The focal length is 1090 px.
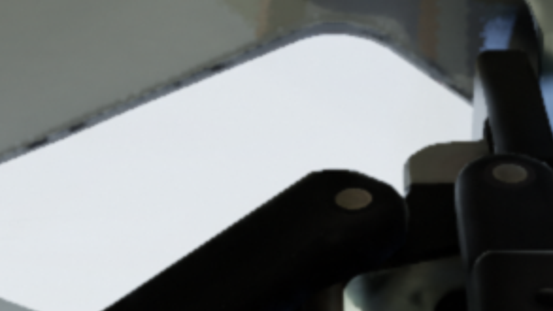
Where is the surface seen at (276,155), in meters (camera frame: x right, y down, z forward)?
(0.000, 0.000, 0.210)

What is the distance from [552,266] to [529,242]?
11 millimetres

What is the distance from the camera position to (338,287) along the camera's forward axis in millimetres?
120

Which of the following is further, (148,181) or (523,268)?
(148,181)

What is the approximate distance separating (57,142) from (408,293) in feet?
0.360

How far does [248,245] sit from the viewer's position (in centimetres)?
11.2

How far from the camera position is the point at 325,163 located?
0.211 metres

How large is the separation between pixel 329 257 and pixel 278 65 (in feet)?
0.236

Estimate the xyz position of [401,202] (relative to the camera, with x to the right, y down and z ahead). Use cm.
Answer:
(1.4, 0.5, 12.0)

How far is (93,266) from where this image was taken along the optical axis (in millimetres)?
274

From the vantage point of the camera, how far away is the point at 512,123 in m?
0.141

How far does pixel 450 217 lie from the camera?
0.127 m

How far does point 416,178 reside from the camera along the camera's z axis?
13.5 cm

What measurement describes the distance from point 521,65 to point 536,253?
60 millimetres

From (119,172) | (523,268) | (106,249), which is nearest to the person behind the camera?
(523,268)

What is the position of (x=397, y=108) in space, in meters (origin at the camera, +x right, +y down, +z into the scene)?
(0.021, -0.008, 0.189)

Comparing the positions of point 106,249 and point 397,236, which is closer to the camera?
point 397,236

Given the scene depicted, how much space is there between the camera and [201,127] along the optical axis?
0.664 feet

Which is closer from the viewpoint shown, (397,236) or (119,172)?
(397,236)

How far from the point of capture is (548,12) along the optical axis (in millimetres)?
147

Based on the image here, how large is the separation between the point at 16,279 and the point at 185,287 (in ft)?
0.632

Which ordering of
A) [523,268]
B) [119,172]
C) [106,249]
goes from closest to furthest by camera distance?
[523,268]
[119,172]
[106,249]

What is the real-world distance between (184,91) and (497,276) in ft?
0.331
